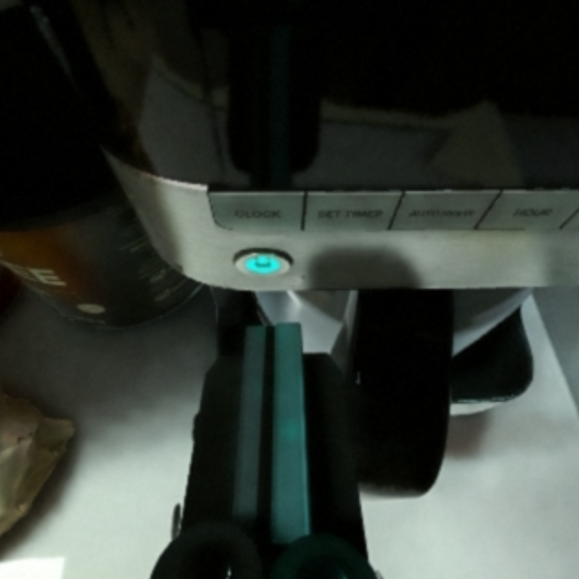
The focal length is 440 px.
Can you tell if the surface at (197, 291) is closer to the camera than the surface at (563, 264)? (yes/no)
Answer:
no
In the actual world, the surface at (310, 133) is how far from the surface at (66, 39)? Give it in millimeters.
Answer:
33
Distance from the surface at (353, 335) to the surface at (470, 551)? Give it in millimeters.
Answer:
233
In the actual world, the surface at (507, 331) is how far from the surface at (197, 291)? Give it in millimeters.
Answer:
224
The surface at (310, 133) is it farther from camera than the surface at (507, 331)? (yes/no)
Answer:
no
